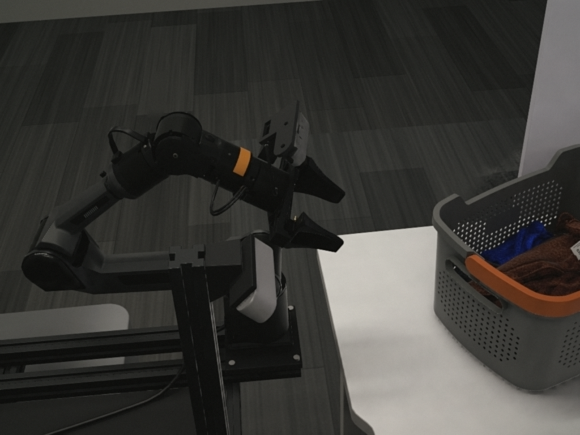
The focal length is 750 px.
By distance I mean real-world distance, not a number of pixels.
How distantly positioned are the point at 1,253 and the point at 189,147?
189.9cm

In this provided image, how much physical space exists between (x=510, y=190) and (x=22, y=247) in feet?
6.232

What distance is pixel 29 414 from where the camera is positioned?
1.076 metres

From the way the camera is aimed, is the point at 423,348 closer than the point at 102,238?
Yes

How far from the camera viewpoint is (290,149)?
34.90 inches

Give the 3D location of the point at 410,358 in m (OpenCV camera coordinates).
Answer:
(0.181, 0.212, 1.134)

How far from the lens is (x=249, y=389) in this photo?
2.056 meters

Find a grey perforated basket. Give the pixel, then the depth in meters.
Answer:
(531, 370), 1.042 meters

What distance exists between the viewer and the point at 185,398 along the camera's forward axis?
3.576 ft

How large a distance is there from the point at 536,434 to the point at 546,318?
0.171m

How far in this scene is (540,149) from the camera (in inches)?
56.87

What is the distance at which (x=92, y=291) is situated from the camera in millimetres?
1059

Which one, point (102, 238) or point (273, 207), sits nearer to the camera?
point (273, 207)

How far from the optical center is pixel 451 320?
3.758 feet

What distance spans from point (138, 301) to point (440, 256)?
56.52 inches

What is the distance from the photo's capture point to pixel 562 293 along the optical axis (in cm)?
108.8

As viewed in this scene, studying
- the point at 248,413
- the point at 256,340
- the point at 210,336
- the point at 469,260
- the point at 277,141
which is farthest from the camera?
the point at 248,413

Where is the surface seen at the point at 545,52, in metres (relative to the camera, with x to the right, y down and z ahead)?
(0.451, -0.290, 1.327)
